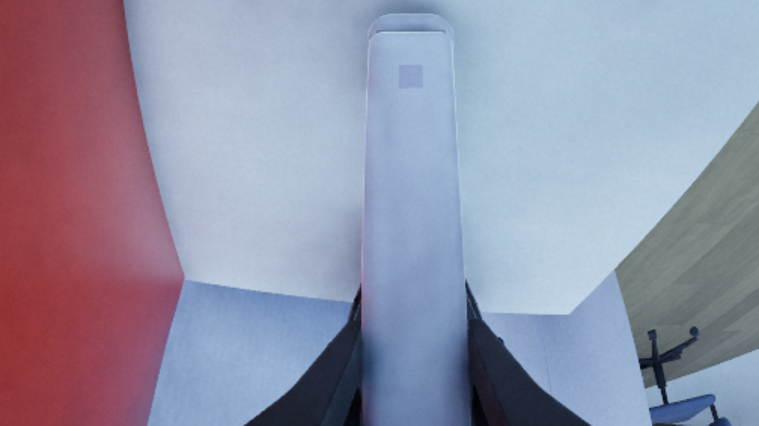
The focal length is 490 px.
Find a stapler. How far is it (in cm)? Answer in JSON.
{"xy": [401, 384], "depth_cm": 9.2}
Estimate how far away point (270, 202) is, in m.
0.22
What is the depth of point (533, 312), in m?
0.32
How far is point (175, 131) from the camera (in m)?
0.19
